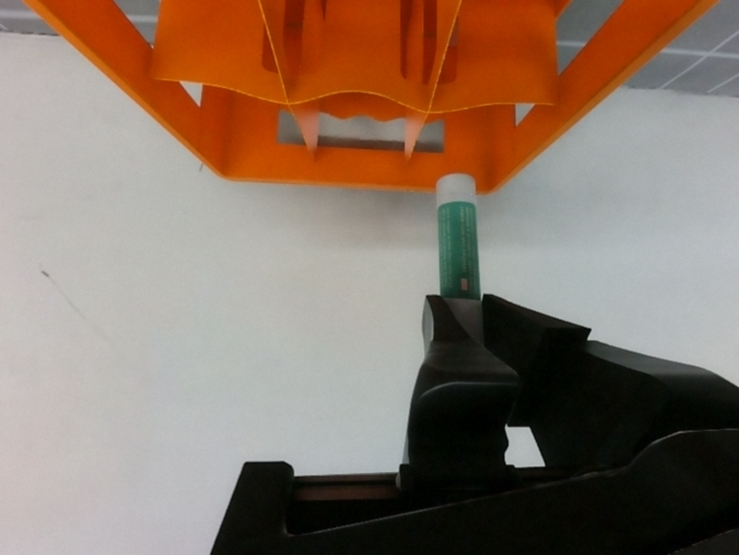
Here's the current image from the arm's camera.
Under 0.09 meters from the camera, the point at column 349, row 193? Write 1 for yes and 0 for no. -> 0
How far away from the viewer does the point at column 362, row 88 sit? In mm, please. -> That's 108 millimeters.
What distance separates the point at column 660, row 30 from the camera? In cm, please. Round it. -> About 7 centimeters.
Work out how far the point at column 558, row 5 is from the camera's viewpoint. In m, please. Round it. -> About 0.11 meters from the camera.
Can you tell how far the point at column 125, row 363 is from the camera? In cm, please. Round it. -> It's 18 centimeters away.
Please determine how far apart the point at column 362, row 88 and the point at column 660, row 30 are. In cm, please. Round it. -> ~10 centimeters
